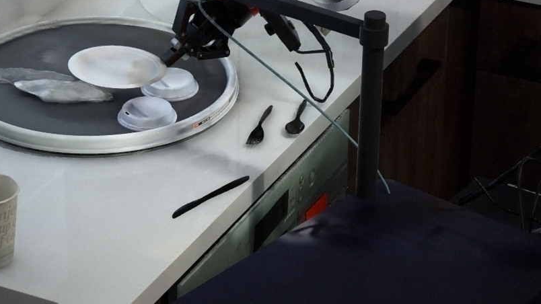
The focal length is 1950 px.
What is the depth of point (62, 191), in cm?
286.3
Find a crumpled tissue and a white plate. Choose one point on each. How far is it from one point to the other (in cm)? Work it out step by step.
Crumpled tissue: at (59, 93), depth ≈ 306.4 cm
White plate: at (100, 62), depth ≈ 303.6 cm
Gap across the image ≈ 8.2 cm
Depth gap = 306.4 - 303.6 = 2.8 cm
Total distance = √(gap across the image² + depth gap²) = √(8.2² + 2.8²) = 8.7 cm
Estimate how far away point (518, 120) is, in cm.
366.0
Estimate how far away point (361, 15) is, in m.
3.404
